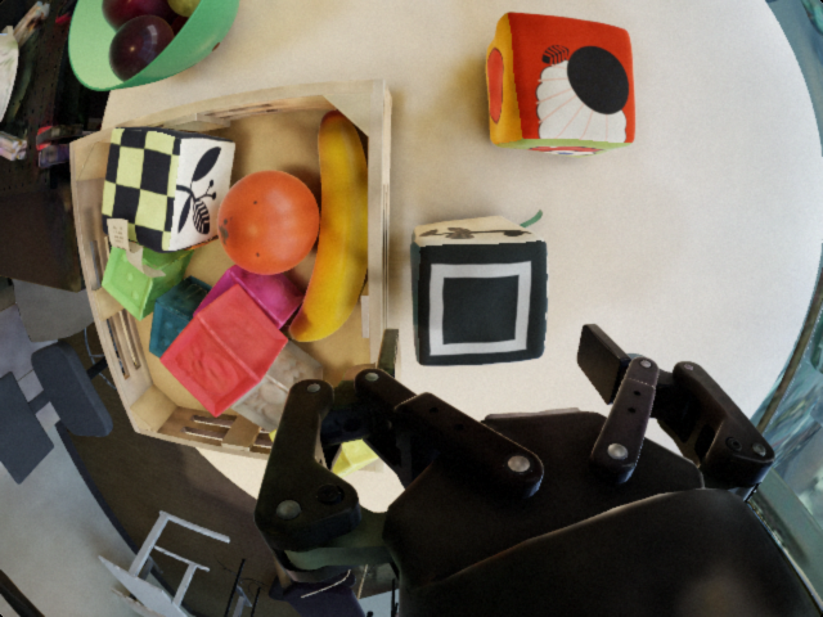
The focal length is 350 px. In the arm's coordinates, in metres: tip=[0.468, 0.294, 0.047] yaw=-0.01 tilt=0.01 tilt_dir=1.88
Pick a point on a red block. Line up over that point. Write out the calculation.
Red block: at (224, 334)
Where the gripper would land: (480, 311)
Offset right in the picture ~ -0.149 m
Offset up in the picture ~ -0.005 m
Picture right, in the arm's axes = (cos(yaw), sin(yaw)) = (cos(-0.01), sin(-0.01)) = (1.000, -0.010)
Picture up, in the arm's axes = (-sin(yaw), cos(yaw)) = (0.010, 1.000)
Move = offset right * picture right + offset up * picture up = -0.149 * (1.000, -0.010) + (-0.005) * (0.010, 1.000) = (-0.149, -0.004) m
Target = tip + move = (0.468, 0.294) + (-0.149, -0.004) = (0.319, 0.290) m
Length of the move = sqrt((-0.149)**2 + (-0.004)**2) = 0.149 m
Lined up before the move (within 0.02 m)? 0.149 >= 0.02, so no
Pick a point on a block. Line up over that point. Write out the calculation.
Block: at (166, 189)
Where the gripper would land: (480, 311)
Offset right in the picture ~ -0.186 m
Offset up in the picture ~ 0.083 m
Picture right, in the arm's axes = (cos(yaw), sin(yaw)) = (cos(-0.01), sin(-0.01)) = (1.000, -0.010)
Picture up, in the arm's axes = (-sin(yaw), cos(yaw)) = (0.010, 1.000)
Move = offset right * picture right + offset up * picture up = -0.186 * (1.000, -0.010) + 0.083 * (0.010, 1.000) = (-0.185, 0.085) m
Target = tip + move = (0.468, 0.294) + (-0.185, 0.085) = (0.283, 0.379) m
Length of the move = sqrt((-0.185)**2 + 0.085**2) = 0.204 m
Lined up before the move (within 0.02 m)? 0.204 >= 0.02, so no
